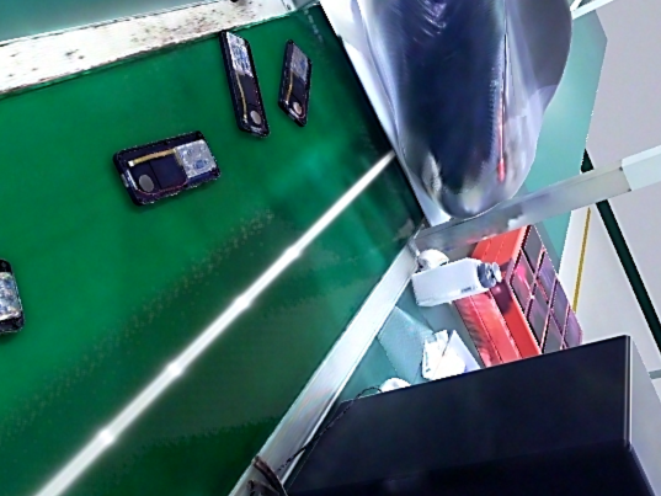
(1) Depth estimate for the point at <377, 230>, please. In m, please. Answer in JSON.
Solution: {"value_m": 1.05}
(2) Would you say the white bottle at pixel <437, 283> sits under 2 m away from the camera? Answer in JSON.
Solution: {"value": true}
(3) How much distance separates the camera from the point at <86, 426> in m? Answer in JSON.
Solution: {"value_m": 0.54}
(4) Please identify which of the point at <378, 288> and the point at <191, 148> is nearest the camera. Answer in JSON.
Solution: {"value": "point at <191, 148>"}
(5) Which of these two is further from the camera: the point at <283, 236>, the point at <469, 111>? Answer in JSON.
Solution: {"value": "point at <469, 111>"}
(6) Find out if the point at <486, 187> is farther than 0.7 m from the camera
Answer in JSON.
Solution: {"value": true}
